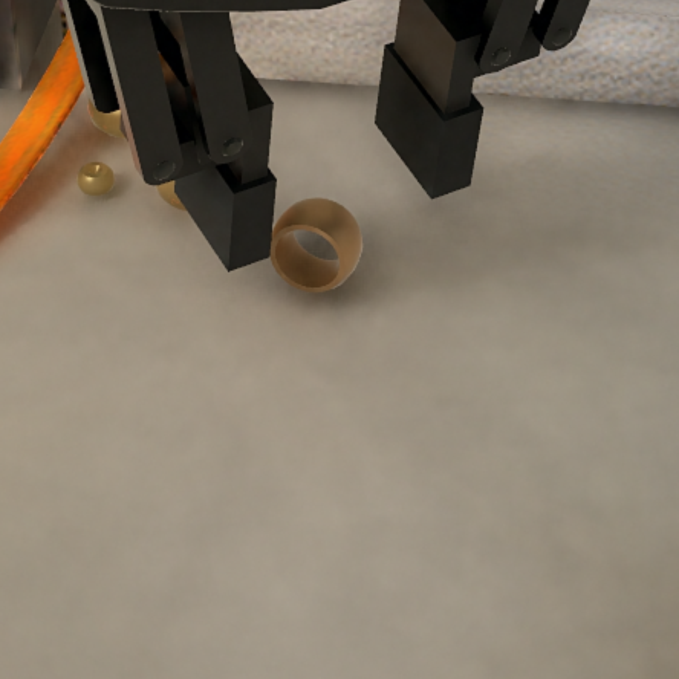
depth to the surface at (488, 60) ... 37.8 cm
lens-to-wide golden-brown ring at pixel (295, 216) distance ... 39.6 cm
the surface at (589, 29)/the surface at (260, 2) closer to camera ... the surface at (260, 2)
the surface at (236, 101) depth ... 35.6 cm
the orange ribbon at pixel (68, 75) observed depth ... 42.6 cm
